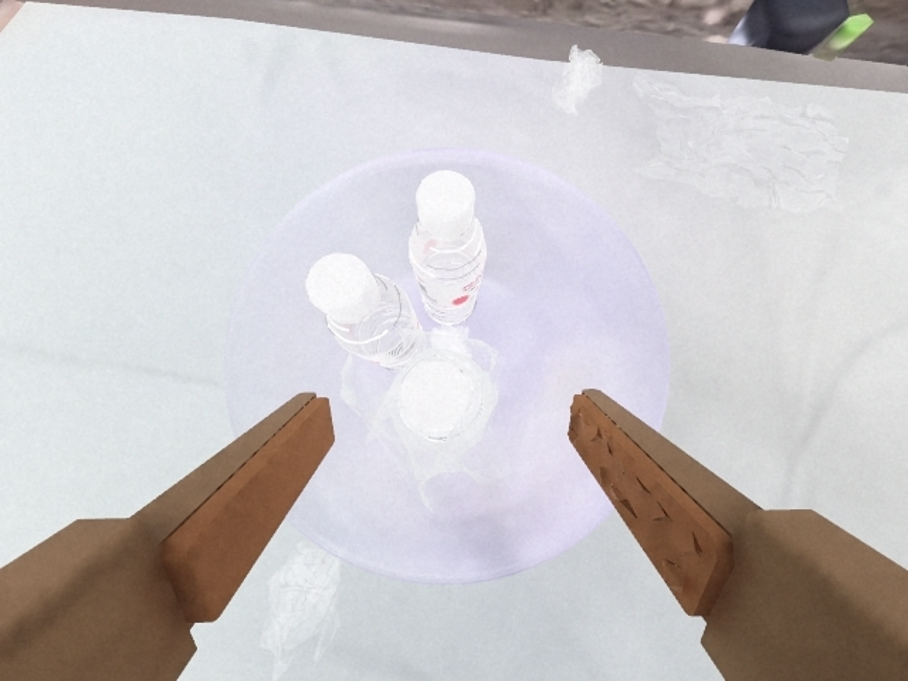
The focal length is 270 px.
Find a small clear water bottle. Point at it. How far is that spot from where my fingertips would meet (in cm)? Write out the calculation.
Where the fingertips would meet: at (449, 420), depth ~ 6.4 cm
Small clear water bottle: at (447, 283), depth ~ 19.5 cm
Forward = object depth - fingertip depth = 19.5 - 6.4 = 13.1 cm
Right of the fingertips ~ -0.4 cm
Down from the fingertips ~ -6.0 cm
Total distance = sqrt(forward**2 + right**2 + down**2) = sqrt(13.1**2 + (-0.4)**2 + (-6.0)**2) = 14.4 cm
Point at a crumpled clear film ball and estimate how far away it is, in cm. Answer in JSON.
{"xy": [288, 623], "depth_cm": 20.8}
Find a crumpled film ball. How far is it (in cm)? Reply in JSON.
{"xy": [576, 71], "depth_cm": 34.0}
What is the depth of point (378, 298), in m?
0.153
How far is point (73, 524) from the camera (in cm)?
2.6
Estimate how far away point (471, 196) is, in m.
0.147
